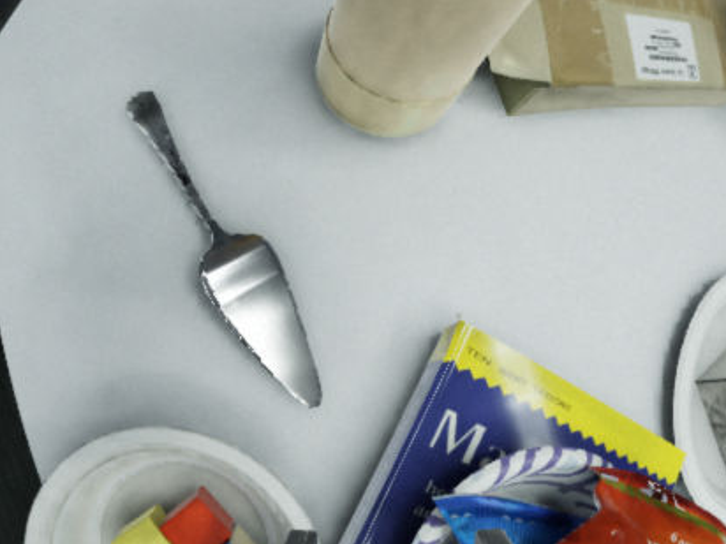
lens-to-white plate at (711,337) distance:
0.369 m
the metal cake server at (254,273) ↔ the white plate at (711,337) distance:
0.356 m
the spot at (651,259) z distance from camera:
0.369 m
the spot at (400,441) depth value:
0.273 m
range to the metal cake server at (254,273):
0.299 m
camera depth of the spot at (557,391):
0.286 m
sensor-to-spot at (221,166) distance:
0.317 m
